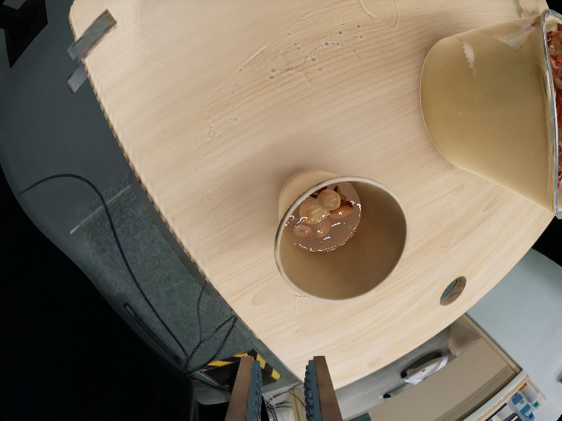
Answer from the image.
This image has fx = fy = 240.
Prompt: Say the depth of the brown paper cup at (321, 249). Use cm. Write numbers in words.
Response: seventeen centimetres

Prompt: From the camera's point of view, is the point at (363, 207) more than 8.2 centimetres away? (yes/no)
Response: yes

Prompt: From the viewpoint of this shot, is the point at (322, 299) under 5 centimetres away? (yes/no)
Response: no

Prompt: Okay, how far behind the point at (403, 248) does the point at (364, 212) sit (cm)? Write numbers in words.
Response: four centimetres

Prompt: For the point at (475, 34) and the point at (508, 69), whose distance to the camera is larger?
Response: the point at (475, 34)

